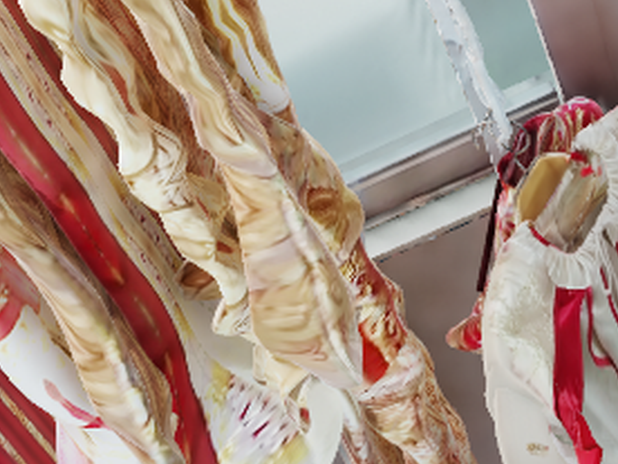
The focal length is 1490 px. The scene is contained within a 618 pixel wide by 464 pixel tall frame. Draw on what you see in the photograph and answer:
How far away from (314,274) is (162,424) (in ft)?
0.869

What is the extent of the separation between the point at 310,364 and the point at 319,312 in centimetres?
6.7

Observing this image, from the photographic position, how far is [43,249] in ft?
4.875

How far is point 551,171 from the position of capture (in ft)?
5.860

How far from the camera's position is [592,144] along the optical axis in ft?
5.961

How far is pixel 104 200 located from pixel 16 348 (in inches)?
7.40

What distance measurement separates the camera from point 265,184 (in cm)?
146.3

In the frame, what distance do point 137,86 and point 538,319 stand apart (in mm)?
547

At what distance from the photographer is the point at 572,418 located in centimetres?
169.9

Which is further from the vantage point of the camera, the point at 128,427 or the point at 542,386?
the point at 542,386

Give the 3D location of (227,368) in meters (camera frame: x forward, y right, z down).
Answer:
(1.805, -0.099, 0.166)

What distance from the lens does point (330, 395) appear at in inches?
73.24

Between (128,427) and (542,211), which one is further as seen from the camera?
(542,211)

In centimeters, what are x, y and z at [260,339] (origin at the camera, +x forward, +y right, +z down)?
(156.6, -5.1, 11.3)

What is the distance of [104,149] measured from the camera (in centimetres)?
170.8

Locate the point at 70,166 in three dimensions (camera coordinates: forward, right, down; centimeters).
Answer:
(155.0, -24.9, -6.8)

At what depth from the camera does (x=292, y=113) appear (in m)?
1.578

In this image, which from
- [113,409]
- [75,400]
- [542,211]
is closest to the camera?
[113,409]

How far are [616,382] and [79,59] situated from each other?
0.835 meters

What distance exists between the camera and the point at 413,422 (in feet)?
6.421

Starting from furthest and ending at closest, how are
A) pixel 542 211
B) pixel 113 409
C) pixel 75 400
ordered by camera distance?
pixel 542 211 → pixel 75 400 → pixel 113 409

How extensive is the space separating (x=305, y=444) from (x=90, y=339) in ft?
1.539
